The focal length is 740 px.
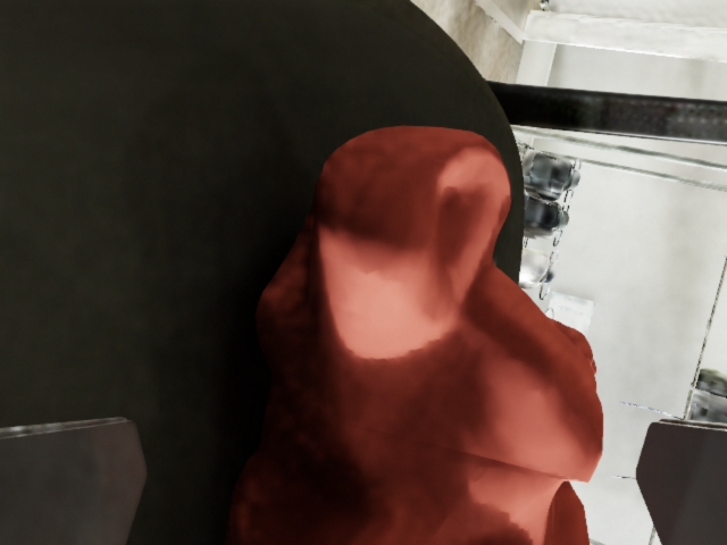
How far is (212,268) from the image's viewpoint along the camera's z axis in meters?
0.180

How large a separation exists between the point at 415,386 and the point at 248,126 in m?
0.076

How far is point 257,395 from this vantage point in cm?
20.8

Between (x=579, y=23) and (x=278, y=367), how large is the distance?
1862mm

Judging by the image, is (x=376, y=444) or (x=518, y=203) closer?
(x=376, y=444)

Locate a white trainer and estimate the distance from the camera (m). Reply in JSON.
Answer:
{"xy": [533, 268], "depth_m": 1.585}

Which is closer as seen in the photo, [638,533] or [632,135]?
[632,135]

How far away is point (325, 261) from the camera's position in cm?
15.3

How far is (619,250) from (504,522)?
5.882ft

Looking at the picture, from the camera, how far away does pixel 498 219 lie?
17.6 cm

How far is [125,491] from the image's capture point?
0.102 m

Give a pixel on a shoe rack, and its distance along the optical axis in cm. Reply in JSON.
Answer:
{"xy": [569, 141], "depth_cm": 143.1}

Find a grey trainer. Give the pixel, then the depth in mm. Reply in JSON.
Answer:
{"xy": [543, 185], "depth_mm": 1649}

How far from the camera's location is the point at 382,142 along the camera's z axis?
0.157 m

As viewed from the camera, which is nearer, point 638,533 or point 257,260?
point 257,260

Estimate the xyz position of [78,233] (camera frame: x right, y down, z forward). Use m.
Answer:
(-0.054, -0.007, 0.141)

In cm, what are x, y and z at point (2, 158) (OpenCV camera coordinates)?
(-6.1, -1.9, 12.4)

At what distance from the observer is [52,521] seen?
0.080m

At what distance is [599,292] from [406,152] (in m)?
1.824

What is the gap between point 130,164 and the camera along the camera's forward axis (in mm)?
150
